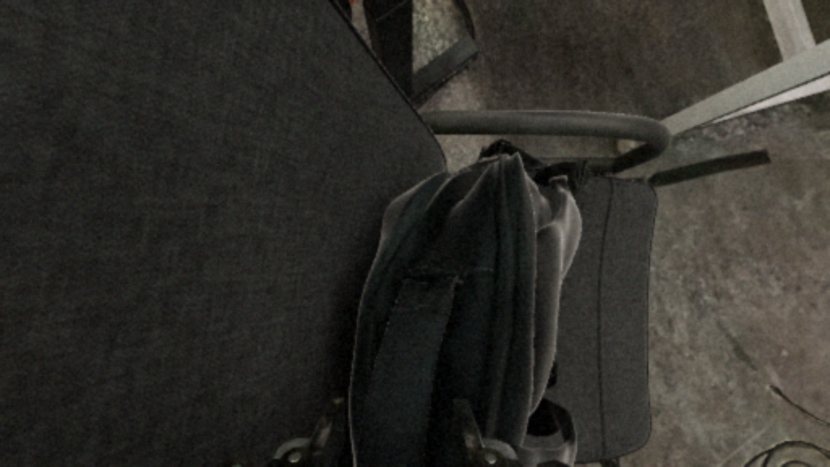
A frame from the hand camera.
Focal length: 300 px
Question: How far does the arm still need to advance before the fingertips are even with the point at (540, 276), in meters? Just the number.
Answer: 0.028

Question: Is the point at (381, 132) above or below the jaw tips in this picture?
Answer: Above.

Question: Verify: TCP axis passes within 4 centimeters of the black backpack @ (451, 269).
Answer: No.

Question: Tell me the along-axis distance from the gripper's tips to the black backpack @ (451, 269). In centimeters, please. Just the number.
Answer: 1.5

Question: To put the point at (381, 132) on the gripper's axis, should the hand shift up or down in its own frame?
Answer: up

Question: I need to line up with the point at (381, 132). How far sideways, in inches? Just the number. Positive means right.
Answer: -0.8

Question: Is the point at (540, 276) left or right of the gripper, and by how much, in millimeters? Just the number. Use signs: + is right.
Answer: +82

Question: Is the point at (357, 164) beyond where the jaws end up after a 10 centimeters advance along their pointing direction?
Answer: No.

